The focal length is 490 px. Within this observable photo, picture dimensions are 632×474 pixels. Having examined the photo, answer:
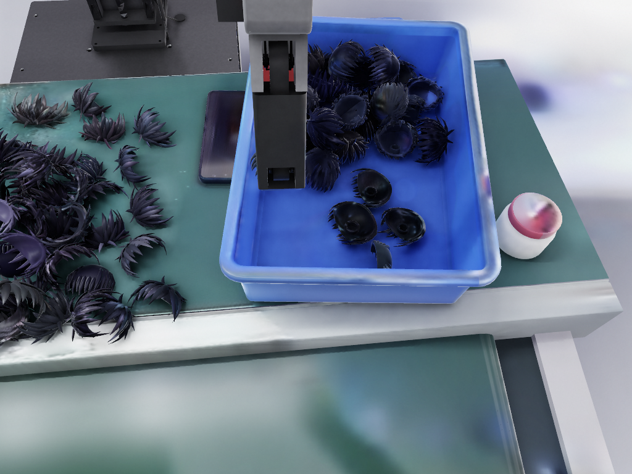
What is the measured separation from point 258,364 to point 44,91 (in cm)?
51.2

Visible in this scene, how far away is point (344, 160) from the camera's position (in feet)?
2.169

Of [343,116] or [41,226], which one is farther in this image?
[343,116]

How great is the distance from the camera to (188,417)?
0.537 metres

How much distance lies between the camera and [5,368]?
0.530 metres

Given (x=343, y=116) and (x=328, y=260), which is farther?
(x=343, y=116)

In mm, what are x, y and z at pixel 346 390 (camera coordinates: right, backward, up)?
(35, -560, -174)

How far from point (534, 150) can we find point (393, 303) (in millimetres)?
329

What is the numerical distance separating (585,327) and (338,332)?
32.4cm

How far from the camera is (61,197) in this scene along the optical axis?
617 mm

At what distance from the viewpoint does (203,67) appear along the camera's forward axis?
3.826 feet

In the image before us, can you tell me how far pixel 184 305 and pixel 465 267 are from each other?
322mm

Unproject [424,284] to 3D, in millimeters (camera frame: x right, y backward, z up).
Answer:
(107, -490, -47)

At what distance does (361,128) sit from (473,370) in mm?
341

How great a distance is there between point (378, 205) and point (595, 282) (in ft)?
0.925

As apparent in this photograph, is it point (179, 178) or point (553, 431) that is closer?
point (553, 431)

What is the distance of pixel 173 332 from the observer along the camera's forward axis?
21.54 inches

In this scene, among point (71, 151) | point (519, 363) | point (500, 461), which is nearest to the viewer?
point (500, 461)

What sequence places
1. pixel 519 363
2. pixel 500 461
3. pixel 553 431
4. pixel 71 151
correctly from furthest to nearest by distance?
pixel 71 151
pixel 519 363
pixel 553 431
pixel 500 461

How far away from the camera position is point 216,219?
0.624 metres

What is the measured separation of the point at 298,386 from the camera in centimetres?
56.0

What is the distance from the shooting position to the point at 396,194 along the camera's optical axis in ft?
2.144

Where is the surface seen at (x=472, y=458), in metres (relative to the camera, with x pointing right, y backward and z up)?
(0.167, -0.529, -0.237)
